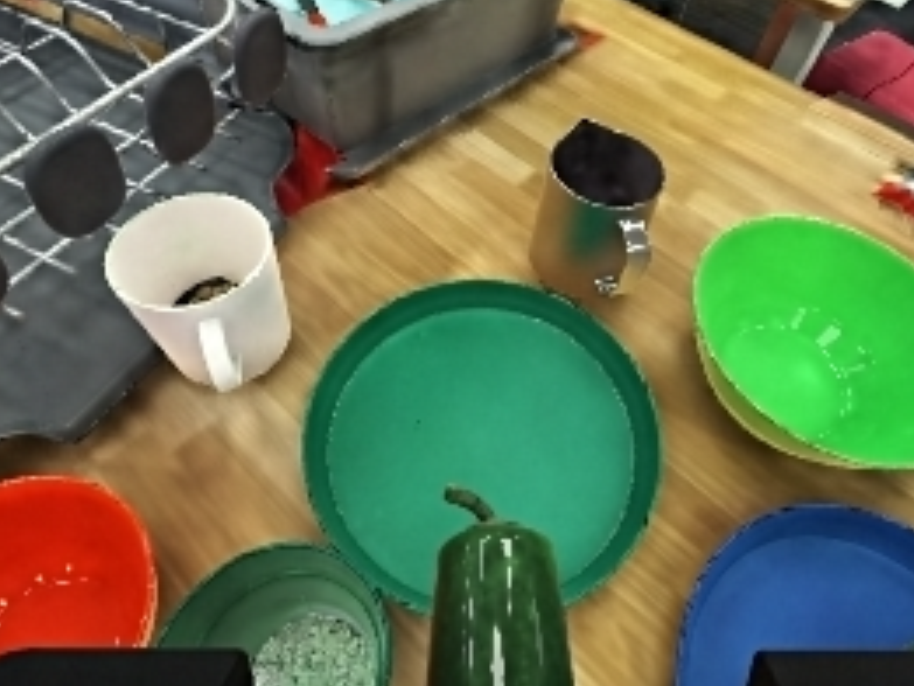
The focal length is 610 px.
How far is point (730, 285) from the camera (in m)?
0.382
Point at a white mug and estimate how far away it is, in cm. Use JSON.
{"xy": [243, 246], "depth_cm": 33.5}
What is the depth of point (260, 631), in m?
0.251
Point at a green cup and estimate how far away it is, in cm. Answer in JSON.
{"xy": [288, 593], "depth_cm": 24.1}
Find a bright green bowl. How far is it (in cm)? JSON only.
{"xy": [880, 376], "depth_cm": 36.4}
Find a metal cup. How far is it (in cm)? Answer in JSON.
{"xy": [618, 211], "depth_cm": 33.7}
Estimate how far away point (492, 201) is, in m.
0.448
